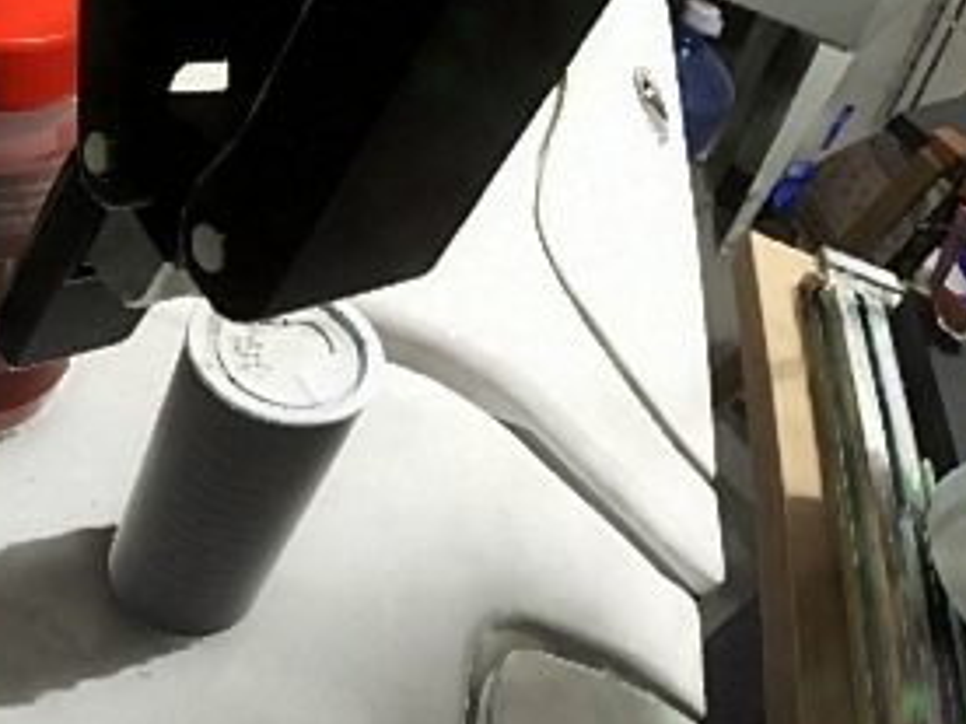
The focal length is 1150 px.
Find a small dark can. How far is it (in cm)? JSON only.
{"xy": [215, 442], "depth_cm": 22.6}
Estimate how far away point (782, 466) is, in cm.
57.5
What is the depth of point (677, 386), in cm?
49.7
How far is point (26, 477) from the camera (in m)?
0.294
